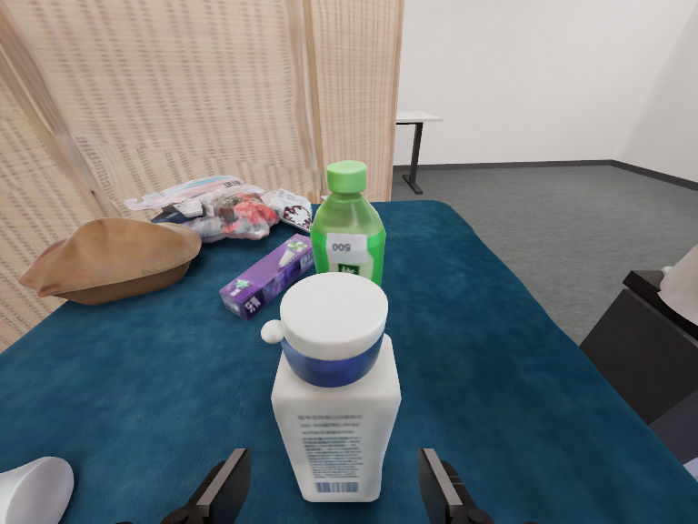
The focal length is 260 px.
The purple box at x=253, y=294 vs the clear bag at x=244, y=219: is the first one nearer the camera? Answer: Yes
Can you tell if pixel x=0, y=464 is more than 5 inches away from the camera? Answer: Yes
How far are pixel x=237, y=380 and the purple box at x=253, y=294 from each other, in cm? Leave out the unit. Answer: 10.9
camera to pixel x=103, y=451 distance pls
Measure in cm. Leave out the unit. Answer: 23.2
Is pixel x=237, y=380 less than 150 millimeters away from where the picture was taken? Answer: No
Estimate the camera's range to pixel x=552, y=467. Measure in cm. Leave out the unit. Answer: 22.1
